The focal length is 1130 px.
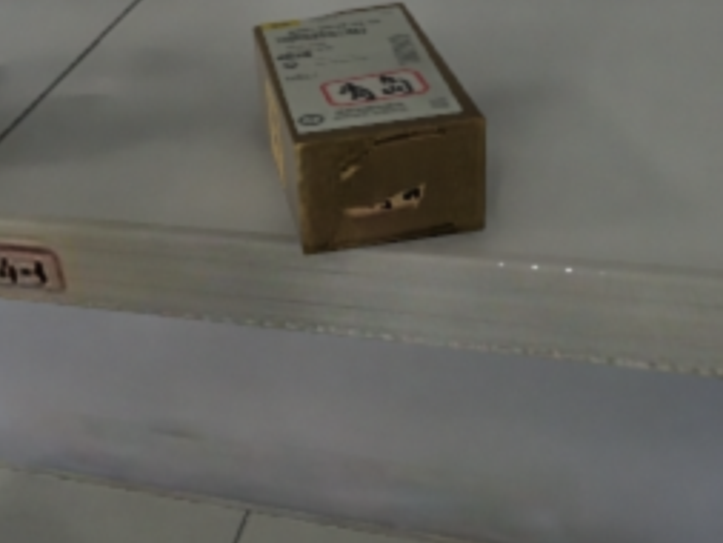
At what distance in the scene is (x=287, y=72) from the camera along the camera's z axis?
0.54 meters

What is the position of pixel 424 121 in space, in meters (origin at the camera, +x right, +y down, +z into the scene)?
(0.026, -0.064, 0.489)

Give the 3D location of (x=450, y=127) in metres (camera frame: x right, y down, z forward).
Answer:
(0.036, -0.061, 0.487)

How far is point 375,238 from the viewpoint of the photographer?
51.0cm

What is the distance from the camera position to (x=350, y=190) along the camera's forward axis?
0.49 m

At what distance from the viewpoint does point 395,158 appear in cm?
49.0

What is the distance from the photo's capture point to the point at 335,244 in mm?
507

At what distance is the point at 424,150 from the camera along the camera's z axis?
1.609ft

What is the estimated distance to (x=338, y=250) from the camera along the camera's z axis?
510mm

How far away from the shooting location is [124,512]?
47.25 inches
